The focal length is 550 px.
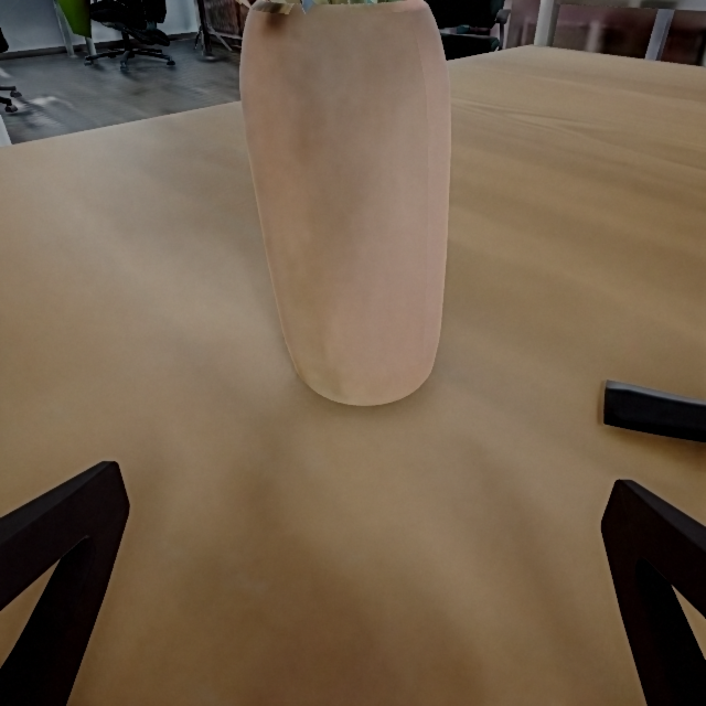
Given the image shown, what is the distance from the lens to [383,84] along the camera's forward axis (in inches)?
4.99

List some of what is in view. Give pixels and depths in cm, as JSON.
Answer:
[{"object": "pink vase", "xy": [317, 72], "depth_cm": 12.5}]

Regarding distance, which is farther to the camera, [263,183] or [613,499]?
[263,183]

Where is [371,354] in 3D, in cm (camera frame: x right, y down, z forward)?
(0.6, 0.1, 17.1)

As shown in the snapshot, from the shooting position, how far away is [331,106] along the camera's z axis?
127mm

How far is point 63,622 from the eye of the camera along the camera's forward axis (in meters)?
0.10

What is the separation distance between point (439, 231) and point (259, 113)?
5.9 centimetres

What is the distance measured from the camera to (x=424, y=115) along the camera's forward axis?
13.5 centimetres

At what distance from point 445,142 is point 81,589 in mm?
132

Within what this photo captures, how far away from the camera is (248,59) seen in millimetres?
134

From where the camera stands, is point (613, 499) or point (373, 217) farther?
point (373, 217)

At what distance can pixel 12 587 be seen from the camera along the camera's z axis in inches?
3.16

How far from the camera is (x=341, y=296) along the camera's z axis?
0.16 metres

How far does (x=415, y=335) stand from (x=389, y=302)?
0.060 ft

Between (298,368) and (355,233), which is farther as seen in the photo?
(298,368)

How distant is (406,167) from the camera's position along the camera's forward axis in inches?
5.46

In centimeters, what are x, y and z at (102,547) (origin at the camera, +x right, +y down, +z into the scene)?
(-4.8, 3.7, 10.5)

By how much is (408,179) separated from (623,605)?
106 mm
